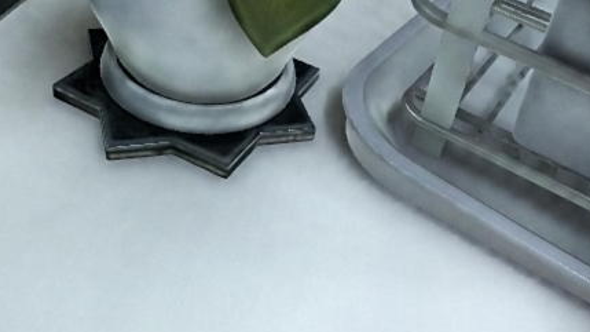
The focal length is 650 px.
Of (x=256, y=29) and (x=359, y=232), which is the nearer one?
(x=256, y=29)

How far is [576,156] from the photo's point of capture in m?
0.29

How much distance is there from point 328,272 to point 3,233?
0.13 meters

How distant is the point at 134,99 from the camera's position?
1.015 ft

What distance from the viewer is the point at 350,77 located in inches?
13.59

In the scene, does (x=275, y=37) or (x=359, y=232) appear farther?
(x=359, y=232)

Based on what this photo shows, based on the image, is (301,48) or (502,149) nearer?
(502,149)

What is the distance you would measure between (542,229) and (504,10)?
0.560ft

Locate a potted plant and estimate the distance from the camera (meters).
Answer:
[206,25], 0.264 meters

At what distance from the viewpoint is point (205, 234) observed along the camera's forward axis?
281 millimetres

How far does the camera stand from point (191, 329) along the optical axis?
246mm

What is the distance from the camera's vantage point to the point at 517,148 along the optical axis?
1.054 ft

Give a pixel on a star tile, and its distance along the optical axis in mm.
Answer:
[202,153], 305 mm

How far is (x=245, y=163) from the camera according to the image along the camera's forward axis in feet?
1.04

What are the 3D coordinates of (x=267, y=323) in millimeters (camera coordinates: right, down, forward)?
(-11, 61, 254)

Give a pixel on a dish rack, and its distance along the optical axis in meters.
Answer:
[475,2], 0.257 meters

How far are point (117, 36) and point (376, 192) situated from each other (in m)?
0.14

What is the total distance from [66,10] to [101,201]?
0.17m

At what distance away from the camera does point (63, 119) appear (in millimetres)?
321

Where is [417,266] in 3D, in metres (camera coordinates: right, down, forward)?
(0.054, 0.044, 0.287)
